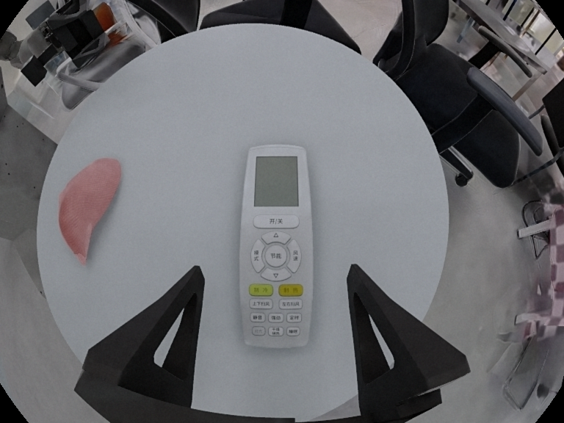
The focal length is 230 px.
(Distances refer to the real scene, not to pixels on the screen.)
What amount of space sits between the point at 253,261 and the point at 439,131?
0.57m

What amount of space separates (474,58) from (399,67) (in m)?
0.55

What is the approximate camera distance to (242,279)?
14.8 cm

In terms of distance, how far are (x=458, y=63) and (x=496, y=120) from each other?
0.27 meters

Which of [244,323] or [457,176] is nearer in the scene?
[244,323]

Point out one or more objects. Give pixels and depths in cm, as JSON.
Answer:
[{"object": "white remote control", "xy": [283, 255], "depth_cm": 15.2}, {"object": "black office chair", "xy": [424, 71], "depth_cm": 49.7}]

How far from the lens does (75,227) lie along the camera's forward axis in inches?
5.95

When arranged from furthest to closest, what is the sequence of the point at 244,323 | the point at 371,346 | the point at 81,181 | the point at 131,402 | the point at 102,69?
1. the point at 102,69
2. the point at 81,181
3. the point at 244,323
4. the point at 371,346
5. the point at 131,402

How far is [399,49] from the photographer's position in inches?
19.40

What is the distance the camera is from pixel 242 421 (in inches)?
1.54

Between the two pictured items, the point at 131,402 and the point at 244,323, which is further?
the point at 244,323

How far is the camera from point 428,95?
1.549 feet

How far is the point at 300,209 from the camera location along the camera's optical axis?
161mm

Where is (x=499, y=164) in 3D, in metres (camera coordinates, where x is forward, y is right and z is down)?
(0.416, 0.601, -0.129)

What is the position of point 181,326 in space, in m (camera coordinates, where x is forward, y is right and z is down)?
(0.100, -0.052, 0.060)

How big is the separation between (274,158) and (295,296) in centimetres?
10.3

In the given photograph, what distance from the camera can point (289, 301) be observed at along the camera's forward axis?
0.469 feet

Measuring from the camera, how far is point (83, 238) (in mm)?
156
